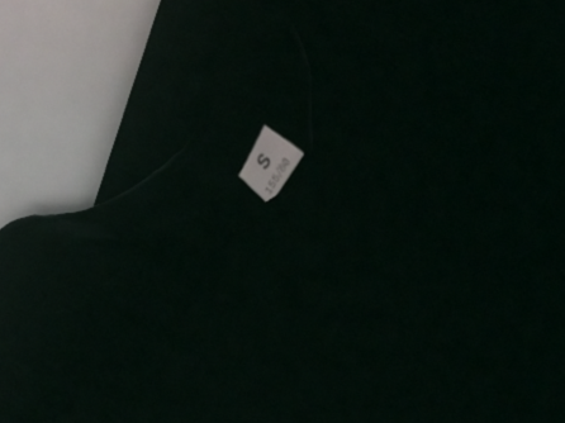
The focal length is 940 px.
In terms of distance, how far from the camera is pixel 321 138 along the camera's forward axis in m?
0.360

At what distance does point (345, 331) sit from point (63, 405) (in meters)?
0.098

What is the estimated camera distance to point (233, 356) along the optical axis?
1.034 ft

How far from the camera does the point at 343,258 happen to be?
341mm

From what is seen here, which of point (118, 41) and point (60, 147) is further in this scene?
point (118, 41)

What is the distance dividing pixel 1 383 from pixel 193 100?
4.96 inches

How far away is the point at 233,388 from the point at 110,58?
13.6cm

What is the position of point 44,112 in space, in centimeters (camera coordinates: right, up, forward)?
(-8.6, 3.6, 34.5)

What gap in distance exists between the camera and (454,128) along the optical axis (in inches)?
14.88

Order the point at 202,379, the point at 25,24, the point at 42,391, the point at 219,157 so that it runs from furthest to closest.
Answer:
the point at 25,24 > the point at 219,157 > the point at 202,379 > the point at 42,391

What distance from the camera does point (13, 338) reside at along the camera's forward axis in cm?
28.7

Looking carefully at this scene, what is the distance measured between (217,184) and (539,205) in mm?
133

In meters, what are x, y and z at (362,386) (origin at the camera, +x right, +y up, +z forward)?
(0.027, -0.060, 0.322)

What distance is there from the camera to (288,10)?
0.382 metres

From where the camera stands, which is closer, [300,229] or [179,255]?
[179,255]

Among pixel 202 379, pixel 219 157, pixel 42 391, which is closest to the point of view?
pixel 42 391

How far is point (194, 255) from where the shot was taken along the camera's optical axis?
12.70 inches

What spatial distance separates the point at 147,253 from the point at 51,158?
0.058m

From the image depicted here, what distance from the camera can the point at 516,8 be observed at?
0.416 meters

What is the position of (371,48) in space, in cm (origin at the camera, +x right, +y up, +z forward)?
(3.7, 6.7, 38.5)

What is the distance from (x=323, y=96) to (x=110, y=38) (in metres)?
0.085

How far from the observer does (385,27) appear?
39.1 cm

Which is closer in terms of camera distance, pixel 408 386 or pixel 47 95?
pixel 408 386
